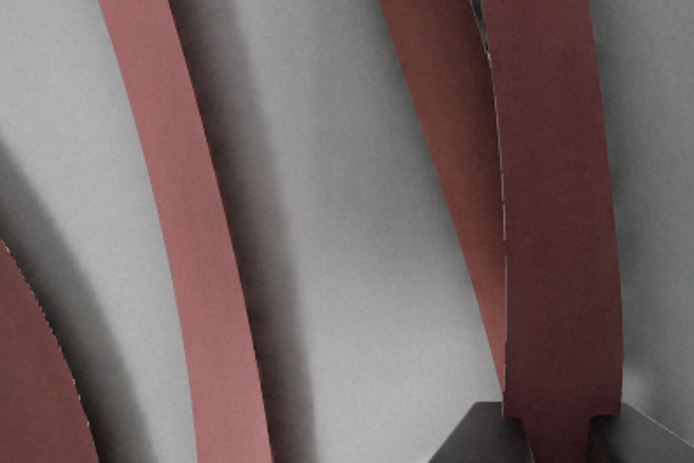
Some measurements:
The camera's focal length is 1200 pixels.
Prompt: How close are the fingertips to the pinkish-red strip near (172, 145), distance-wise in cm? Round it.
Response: Roughly 4 centimetres.

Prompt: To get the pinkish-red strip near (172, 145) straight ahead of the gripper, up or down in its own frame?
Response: Up.

